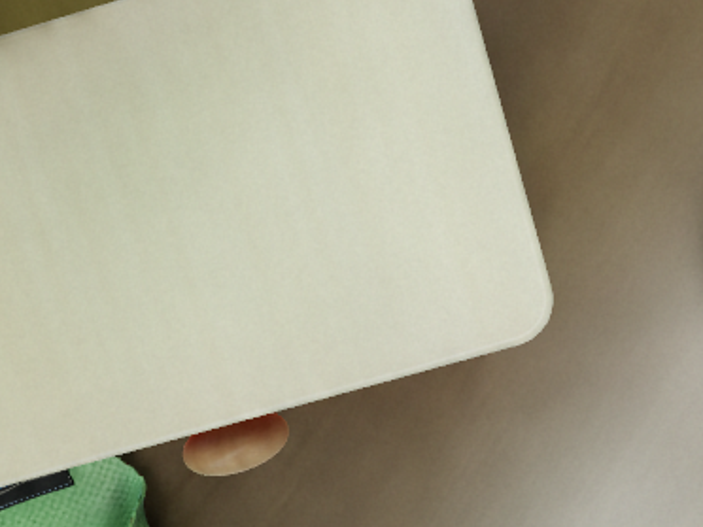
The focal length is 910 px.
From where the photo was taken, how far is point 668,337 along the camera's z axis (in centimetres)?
23.9

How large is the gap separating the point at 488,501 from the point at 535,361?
42mm

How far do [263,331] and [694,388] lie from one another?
14.4cm

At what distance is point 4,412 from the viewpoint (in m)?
0.15

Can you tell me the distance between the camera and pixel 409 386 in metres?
0.25

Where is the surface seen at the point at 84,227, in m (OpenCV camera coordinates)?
(-0.041, -0.005, 0.149)

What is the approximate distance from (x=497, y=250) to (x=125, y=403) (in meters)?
0.06

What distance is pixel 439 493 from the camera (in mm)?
251

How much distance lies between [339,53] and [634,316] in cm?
13.4

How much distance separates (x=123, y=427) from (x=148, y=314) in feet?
0.06

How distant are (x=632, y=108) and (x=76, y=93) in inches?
5.84

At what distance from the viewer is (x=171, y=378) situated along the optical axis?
0.15 meters

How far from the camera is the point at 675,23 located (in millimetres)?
236

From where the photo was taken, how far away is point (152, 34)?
0.479 feet

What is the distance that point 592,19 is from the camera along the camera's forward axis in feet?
0.79

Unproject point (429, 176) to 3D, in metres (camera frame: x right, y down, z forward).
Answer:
(0.012, -0.013, 0.140)

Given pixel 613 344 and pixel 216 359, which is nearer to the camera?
pixel 216 359

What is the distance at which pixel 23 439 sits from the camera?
15.2 centimetres

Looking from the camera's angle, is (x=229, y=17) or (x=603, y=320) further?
(x=603, y=320)

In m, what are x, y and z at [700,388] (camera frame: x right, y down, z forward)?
(0.095, 0.034, 0.238)
